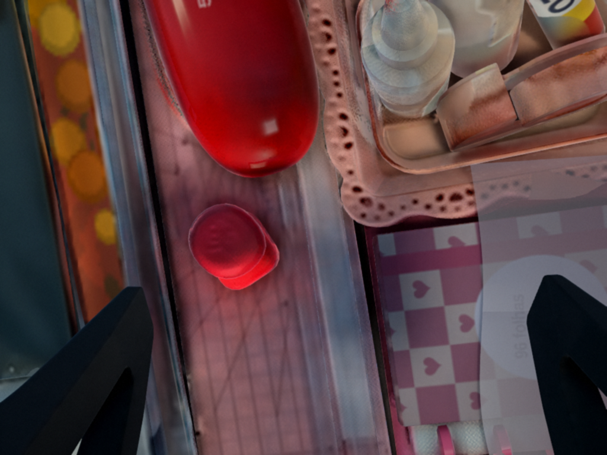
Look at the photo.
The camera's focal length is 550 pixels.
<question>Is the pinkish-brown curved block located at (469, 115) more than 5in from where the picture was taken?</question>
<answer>Yes</answer>
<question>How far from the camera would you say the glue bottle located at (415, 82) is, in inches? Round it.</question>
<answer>~8in</answer>
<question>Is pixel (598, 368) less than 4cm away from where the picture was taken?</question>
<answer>No</answer>
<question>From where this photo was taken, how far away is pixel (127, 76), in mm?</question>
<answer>~253mm</answer>
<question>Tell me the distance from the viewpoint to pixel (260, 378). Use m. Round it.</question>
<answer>~0.27m</answer>
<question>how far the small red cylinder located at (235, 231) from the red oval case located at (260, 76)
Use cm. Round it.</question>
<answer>~7cm</answer>
